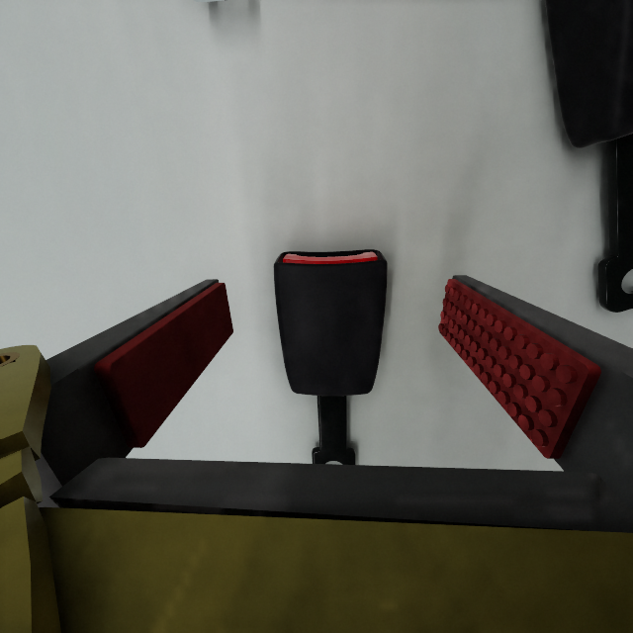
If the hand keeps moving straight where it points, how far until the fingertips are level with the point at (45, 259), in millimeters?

Something like 33 mm.

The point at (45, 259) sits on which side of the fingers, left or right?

Hmm, left.

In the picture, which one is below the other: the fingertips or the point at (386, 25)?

The fingertips appear below the point at (386, 25) in the picture.

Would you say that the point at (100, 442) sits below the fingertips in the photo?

Yep.

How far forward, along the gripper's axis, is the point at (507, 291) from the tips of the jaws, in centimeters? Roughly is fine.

3 cm along the approach axis.

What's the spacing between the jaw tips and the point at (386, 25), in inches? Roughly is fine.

Close to 5 in.

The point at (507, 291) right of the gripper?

yep

